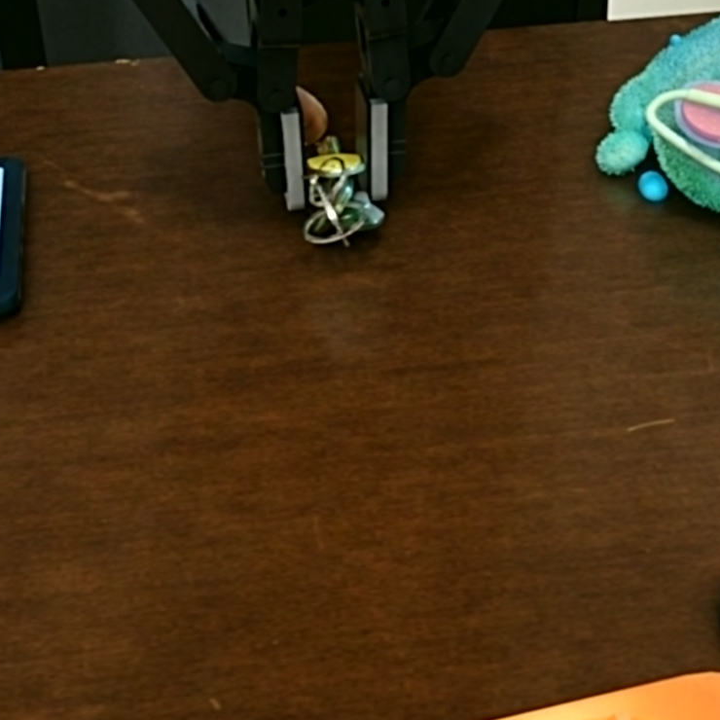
quick q: the spot at pixel column 164, row 183 farther from cam than the spot at pixel column 28, row 0?
A) No
B) Yes
A
is the keys at column 352, row 218 further away than 10 in from cam
A) Yes
B) No
A
The spot at pixel column 262, row 686 or the spot at pixel column 151, row 350, farther from camera?
A) the spot at pixel column 151, row 350
B) the spot at pixel column 262, row 686
A
Give the 3D distance separating the spot at pixel column 164, row 183 and the keys at column 352, row 218.
A) 3.6 in
B) 1.9 in
A
What's the depth to the spot at pixel column 244, row 386?
A) 18.2 in
B) 8.5 in
A
Identify the one closer to the camera: the spot at pixel column 136, row 414 or the spot at pixel column 54, row 651.
A) the spot at pixel column 54, row 651
B) the spot at pixel column 136, row 414
A
Distance between the spot at pixel column 151, row 350 and the spot at pixel column 28, row 0 please
A) 62.7 in
B) 22.9 in
C) 37.9 in
A
